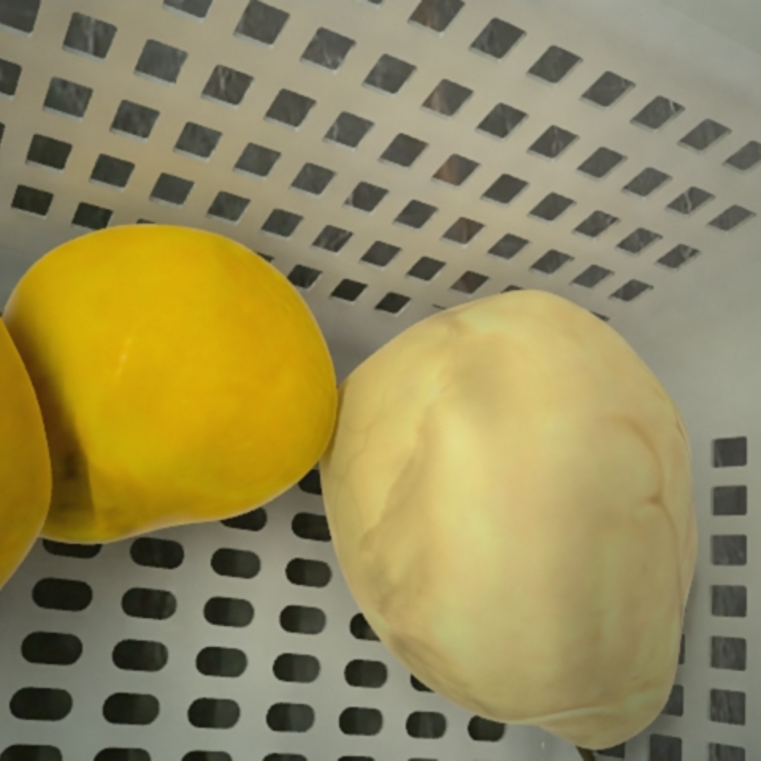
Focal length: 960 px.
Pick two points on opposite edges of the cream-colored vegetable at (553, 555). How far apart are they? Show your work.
True span ≈ 8.3 cm
Endpoints: (391, 339), (665, 704)
Span in the image = √((665 − 391)² + (704 − 339)²) = 456 px
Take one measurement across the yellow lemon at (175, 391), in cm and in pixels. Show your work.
True span ≈ 5.0 cm
Endpoints: (147, 223), (198, 523)
Span in the image = √((198 − 147)² + (523 − 223)²) = 304 px
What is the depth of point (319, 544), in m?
0.202
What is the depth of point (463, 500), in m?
0.149
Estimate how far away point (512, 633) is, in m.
0.154
